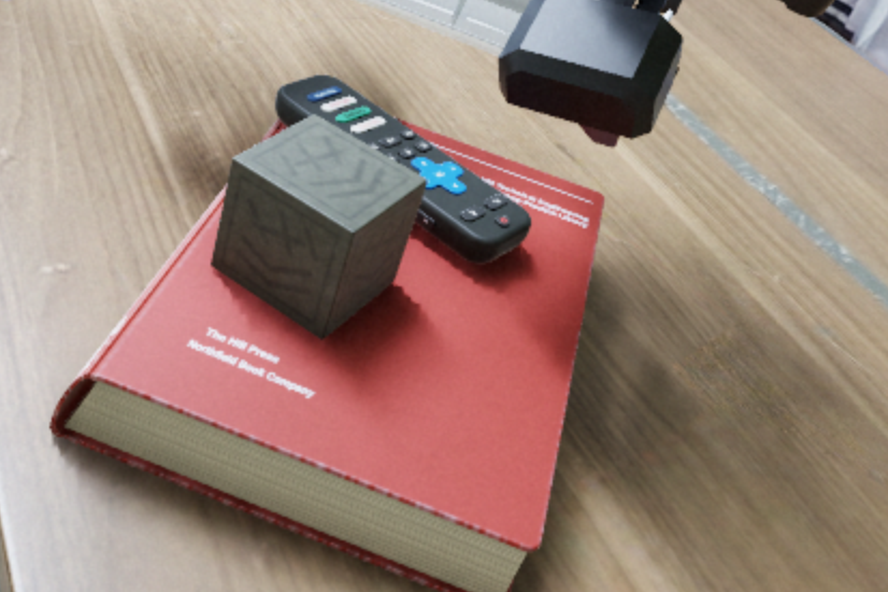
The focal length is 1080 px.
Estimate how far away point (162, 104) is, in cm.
57.6
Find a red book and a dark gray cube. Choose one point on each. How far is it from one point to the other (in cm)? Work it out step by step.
Red book: at (456, 453), depth ≈ 37.4 cm
Dark gray cube: at (310, 229), depth ≈ 38.4 cm
Gap in the image plane ≈ 9.3 cm
Depth gap = 38.4 − 37.4 = 1.0 cm
Distance = √(gap in the image plane² + depth gap²) = √(9.3² + 1.0²) = 9.4 cm
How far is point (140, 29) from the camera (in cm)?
63.6
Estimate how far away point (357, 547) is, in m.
0.374
